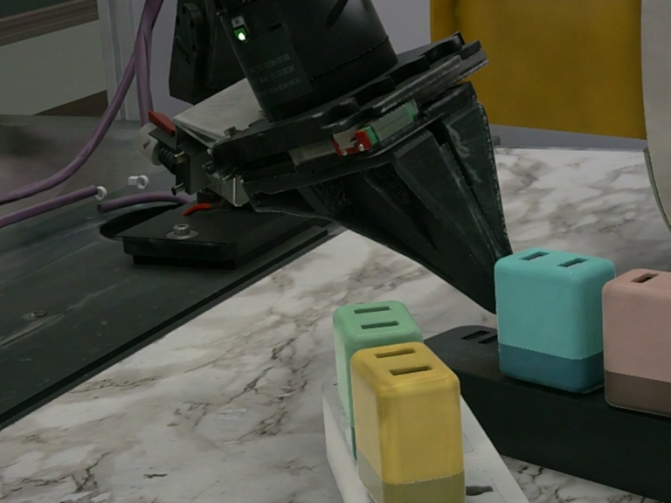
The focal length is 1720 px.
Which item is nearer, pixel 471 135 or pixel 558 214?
pixel 471 135

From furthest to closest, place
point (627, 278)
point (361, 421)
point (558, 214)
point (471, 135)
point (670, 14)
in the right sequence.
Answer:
point (558, 214), point (670, 14), point (471, 135), point (627, 278), point (361, 421)

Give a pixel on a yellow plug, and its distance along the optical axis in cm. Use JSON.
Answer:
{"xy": [405, 437], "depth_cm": 52.6}

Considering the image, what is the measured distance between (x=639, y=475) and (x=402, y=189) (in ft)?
0.467

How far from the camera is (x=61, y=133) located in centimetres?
137.3

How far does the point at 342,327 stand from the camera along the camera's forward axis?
1.920 ft

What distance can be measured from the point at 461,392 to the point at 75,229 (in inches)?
17.62

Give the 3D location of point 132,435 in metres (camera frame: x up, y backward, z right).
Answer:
(-0.076, -0.716, -0.084)

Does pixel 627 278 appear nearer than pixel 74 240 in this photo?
Yes

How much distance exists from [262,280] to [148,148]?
185 mm

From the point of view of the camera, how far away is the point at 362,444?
0.554 m

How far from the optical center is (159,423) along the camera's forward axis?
28.66 inches

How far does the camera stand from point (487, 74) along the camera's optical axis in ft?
2.643

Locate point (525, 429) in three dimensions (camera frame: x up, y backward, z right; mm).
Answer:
(-67, -651, 72)

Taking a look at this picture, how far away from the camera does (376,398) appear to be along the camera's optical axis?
0.527 m

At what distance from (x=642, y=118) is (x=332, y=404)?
0.207 metres

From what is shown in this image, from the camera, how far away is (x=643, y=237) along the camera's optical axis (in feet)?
3.134

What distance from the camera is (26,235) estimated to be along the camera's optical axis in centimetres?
105.5
